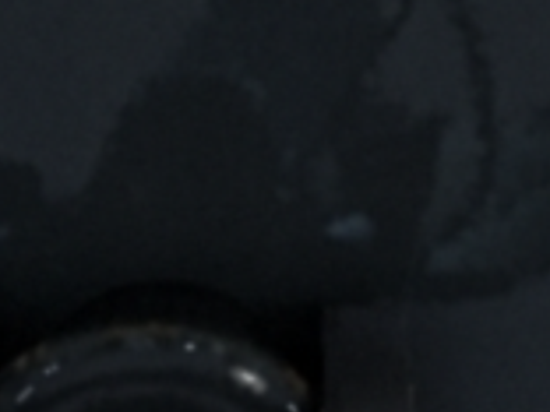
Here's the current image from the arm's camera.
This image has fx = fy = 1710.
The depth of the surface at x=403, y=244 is 14.6 centimetres.
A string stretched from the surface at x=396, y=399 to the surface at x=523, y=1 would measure 3.5 centimetres.
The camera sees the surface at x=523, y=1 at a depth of 14.0 centimetres.
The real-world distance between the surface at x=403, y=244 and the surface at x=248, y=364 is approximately 2.3 centimetres.
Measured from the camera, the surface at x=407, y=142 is 14.3 centimetres away.
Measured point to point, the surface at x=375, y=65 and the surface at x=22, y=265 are 3.4 centimetres apart.
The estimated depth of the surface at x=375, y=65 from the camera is 14.0 centimetres.
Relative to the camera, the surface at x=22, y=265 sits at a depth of 14.5 centimetres.
